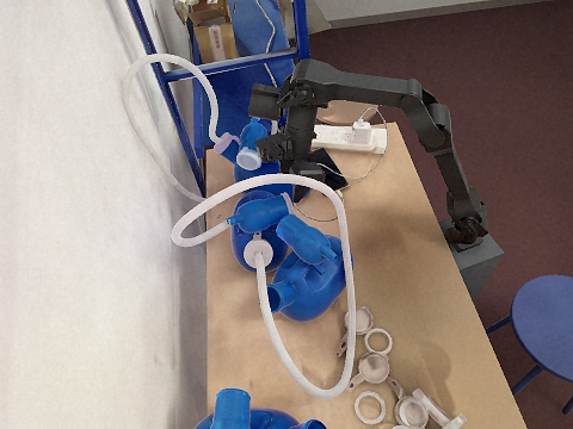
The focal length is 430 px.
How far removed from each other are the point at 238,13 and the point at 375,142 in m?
1.01

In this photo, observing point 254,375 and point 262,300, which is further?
point 254,375

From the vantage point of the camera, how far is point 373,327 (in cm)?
93.0

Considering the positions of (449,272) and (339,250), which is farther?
(449,272)

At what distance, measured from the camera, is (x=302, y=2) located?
1.02 meters

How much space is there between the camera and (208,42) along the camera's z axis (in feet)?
4.99

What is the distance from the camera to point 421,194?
3.764ft

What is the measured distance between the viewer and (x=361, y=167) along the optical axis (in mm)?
1222

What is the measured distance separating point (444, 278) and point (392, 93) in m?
0.48

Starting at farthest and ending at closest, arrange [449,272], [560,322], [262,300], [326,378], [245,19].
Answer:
[245,19] > [560,322] > [449,272] > [326,378] > [262,300]

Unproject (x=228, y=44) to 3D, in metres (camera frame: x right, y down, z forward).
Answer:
(-0.209, -0.615, 1.545)

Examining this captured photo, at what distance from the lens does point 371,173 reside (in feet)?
3.95

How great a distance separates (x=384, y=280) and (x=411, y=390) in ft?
0.81

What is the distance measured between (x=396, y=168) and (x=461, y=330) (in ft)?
1.59

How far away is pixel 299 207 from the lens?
114.5cm

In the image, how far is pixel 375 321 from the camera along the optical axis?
3.078 feet

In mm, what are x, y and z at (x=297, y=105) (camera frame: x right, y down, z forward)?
(21, -204, 798)

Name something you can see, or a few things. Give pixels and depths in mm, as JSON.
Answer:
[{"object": "white tube", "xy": [352, 315], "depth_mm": 903}, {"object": "white spout cap", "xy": [248, 259], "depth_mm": 899}]
